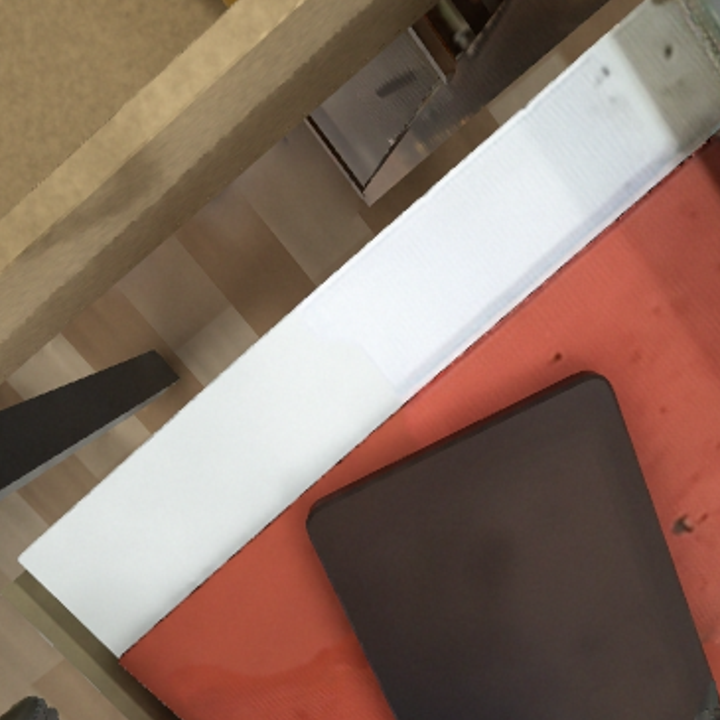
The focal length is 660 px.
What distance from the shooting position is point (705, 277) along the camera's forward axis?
149 mm

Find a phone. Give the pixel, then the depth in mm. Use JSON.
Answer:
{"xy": [496, 679], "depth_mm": 159}

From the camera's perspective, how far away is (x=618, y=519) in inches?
5.97

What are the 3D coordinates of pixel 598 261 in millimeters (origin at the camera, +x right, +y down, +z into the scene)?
(53, -21, 149)

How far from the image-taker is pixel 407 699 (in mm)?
161

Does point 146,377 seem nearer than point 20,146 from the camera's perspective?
No

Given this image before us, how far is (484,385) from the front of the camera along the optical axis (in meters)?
0.154

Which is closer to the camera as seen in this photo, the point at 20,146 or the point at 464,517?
the point at 464,517

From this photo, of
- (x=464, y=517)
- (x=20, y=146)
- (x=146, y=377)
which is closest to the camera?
(x=464, y=517)

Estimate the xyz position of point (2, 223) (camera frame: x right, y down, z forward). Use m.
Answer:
(-0.080, -0.030, 0.152)

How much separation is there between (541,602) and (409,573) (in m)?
0.033

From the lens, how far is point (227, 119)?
175 millimetres

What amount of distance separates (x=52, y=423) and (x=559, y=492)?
495 mm

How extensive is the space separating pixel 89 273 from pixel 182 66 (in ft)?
0.263

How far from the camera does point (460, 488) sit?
5.98 inches

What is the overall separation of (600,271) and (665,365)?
0.088ft

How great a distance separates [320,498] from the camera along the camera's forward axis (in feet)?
0.524

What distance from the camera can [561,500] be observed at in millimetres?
151
